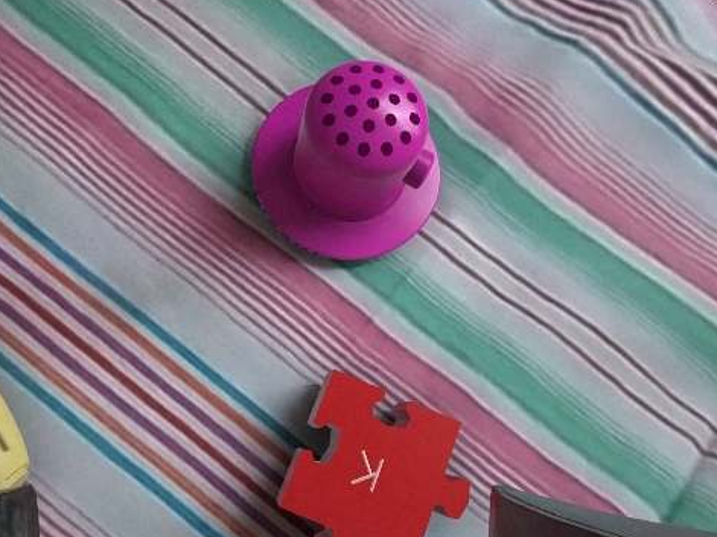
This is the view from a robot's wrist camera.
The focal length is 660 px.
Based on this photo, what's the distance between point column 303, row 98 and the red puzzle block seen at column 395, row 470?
around 0.111 m
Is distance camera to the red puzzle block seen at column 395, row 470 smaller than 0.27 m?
yes
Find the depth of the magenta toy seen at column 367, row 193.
around 0.174 m
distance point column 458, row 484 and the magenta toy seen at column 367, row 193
around 0.077 m
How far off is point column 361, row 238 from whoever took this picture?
around 0.192 m
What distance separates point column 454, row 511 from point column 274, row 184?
around 0.101 m
